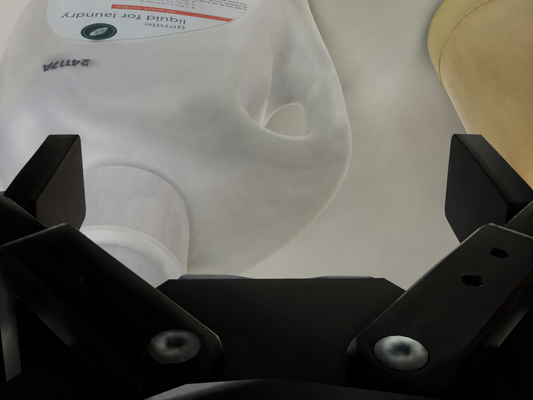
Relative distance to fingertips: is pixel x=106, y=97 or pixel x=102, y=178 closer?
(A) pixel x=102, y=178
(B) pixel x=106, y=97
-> A
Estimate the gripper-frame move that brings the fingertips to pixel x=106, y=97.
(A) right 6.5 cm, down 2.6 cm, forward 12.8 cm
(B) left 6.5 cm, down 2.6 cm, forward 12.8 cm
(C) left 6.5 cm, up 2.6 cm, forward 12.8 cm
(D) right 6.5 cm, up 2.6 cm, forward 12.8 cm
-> B
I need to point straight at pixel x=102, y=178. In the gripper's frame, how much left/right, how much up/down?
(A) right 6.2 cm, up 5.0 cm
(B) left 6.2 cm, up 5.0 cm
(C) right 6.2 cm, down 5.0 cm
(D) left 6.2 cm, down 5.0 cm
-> D
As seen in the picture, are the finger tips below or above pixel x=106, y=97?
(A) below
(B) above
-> A
